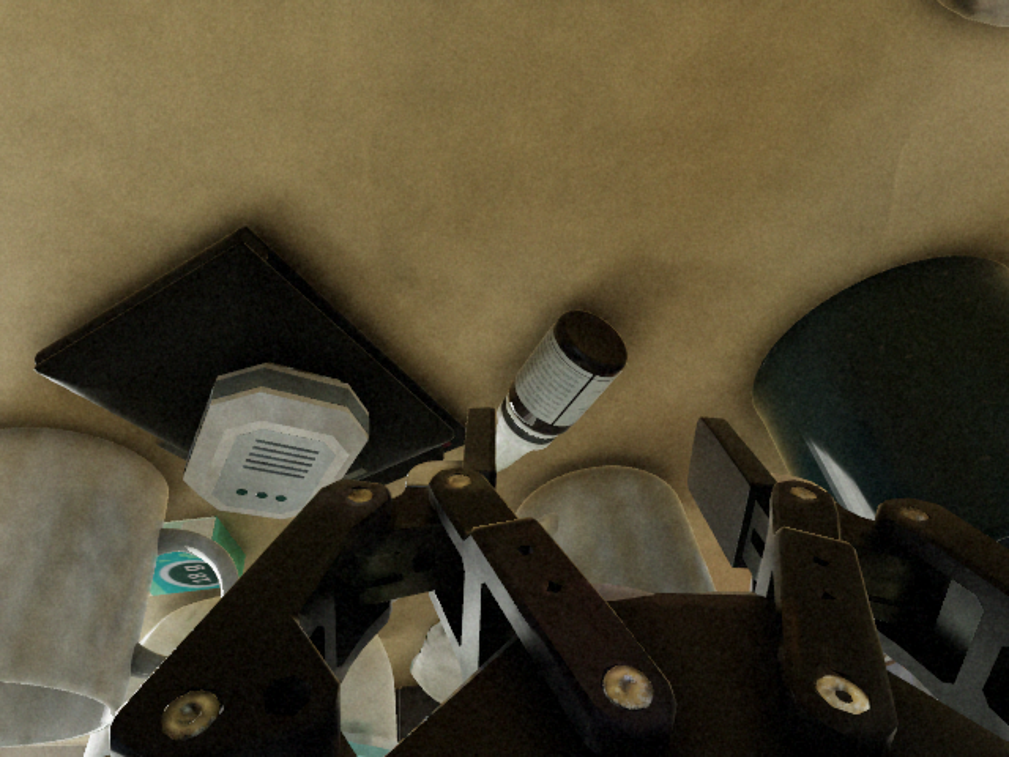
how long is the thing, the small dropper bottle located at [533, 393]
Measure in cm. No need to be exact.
4 cm
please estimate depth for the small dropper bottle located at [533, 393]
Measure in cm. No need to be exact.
20 cm
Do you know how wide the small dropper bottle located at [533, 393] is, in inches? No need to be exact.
1 in
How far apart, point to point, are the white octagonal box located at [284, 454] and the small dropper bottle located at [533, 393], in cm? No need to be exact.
8 cm
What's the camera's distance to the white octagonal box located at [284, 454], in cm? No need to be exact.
18 cm
